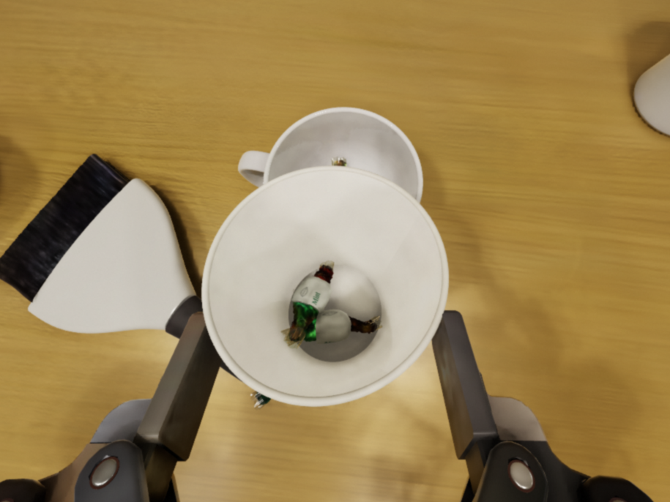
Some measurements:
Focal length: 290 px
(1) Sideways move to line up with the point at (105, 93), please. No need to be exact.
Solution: My estimate is 28 centimeters to the left.
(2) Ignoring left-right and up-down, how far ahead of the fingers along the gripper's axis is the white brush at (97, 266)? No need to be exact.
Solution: 11 centimeters along the approach axis.
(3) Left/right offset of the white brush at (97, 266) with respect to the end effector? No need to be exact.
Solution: Close to 22 centimeters to the left.
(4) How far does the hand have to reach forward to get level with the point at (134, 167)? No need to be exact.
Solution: That'd be 21 centimeters.
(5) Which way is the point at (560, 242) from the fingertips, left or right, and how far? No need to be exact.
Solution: 22 centimeters to the right, roughly.
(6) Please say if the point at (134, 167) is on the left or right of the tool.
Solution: Pretty sure it's left.
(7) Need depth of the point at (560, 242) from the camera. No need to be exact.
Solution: Depth: 30 centimeters.
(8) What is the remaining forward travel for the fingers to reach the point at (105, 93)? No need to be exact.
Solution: It's 28 centimeters.
